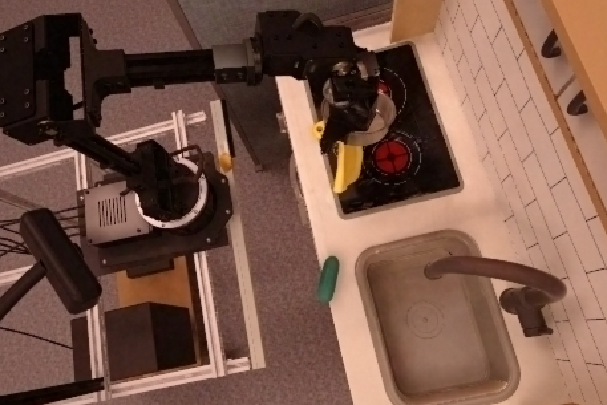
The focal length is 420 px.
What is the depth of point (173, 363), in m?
1.039
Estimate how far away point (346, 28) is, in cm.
38.1
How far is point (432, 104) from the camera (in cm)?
68.5
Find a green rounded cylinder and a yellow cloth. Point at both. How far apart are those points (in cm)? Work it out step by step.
Green rounded cylinder: pixel (327, 282), depth ≈ 62.2 cm
Yellow cloth: pixel (353, 160), depth ≈ 62.9 cm
Gap in the image plane ≈ 18.5 cm
Depth gap = 62.9 − 62.2 = 0.7 cm
Straight-line distance = √(gap in the image plane² + depth gap²) = √(18.5² + 0.7²) = 18.5 cm
